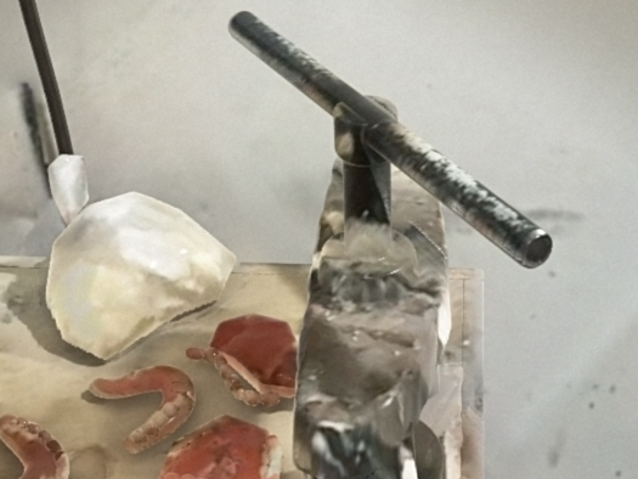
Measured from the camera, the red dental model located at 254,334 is 0.616 metres away.
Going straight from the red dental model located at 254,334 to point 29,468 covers 0.118 metres.
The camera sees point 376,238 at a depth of 0.454 metres.
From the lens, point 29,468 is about 0.567 metres away.
